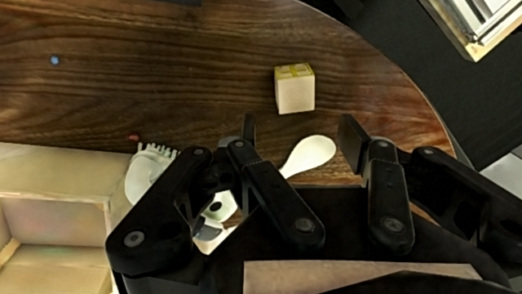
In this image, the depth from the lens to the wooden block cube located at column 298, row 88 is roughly eight inches.
